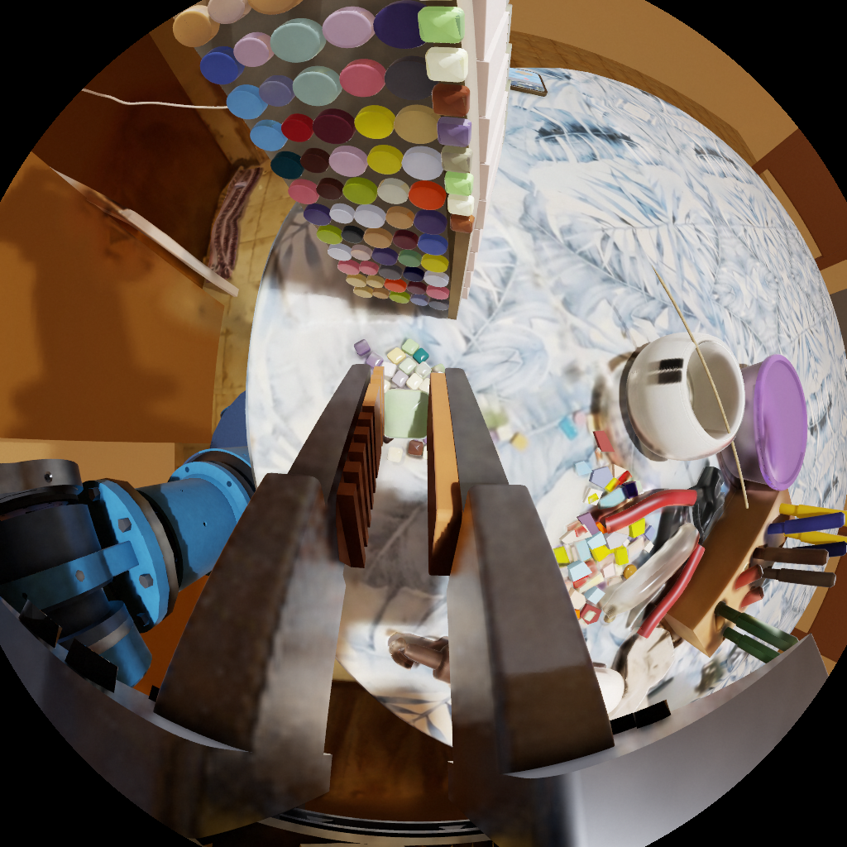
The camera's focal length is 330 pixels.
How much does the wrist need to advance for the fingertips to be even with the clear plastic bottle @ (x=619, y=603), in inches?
Approximately 1.6 inches.

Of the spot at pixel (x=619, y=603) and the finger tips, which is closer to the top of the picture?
The finger tips.

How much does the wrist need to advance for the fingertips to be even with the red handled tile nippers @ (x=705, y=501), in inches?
Approximately 3.9 inches.

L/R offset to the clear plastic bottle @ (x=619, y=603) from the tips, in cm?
18.6 centimetres right.

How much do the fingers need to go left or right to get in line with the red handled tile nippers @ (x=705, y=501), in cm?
29.8 centimetres right.

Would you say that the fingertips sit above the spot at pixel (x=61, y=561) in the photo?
Yes.

